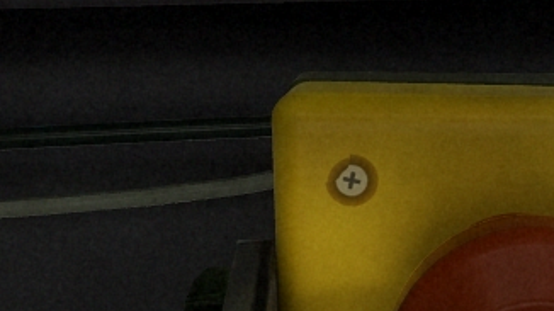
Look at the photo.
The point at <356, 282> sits 14.0 centimetres from the camera.
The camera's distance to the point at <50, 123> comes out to 26.1 centimetres.
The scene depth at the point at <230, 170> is 26.2 centimetres.
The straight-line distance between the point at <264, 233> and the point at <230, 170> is 2.2 centimetres.
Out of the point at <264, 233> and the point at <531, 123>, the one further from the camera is the point at <264, 233>.
